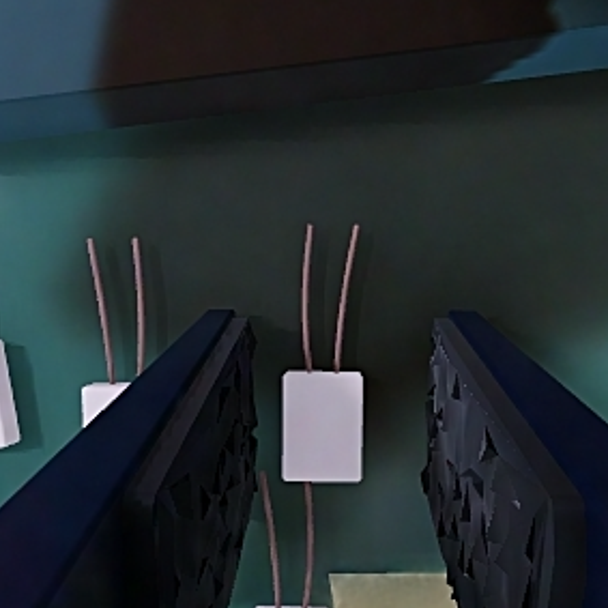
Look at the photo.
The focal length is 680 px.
(1) how far away is point x=488, y=20 from the camera in this shot
Solution: 7.8 cm
(2) How far is point x=215, y=430 from me, looking through this camera?
Solution: 6.1 cm
(3) What's the distance from my viewpoint to point x=480, y=368?
Solution: 6.7 cm
(4) Point x=78, y=22 closer than 20 cm to the lens? (Y/N)
Solution: Y
(5) Does point x=576, y=606 lie beyond 6.1 cm of the camera? (Y/N)
Solution: N
(6) Estimate the true distance between point x=576, y=606 and point x=493, y=366.
Solution: 2.8 cm
(7) Which has more distance from the camera: point x=493, y=366 or point x=424, y=71?
Solution: Point x=424, y=71
